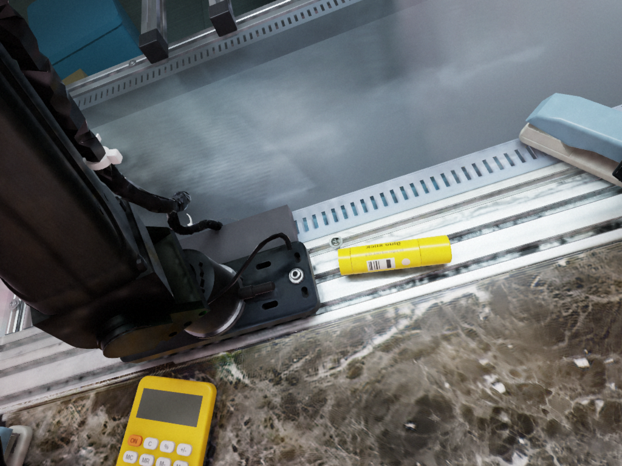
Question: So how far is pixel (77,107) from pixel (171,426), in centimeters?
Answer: Around 27.8 centimetres, point to point.

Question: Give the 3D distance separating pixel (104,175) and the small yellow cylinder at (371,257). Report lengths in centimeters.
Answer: approx 21.7 centimetres

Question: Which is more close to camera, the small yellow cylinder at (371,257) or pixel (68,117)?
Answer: The closer one is pixel (68,117).

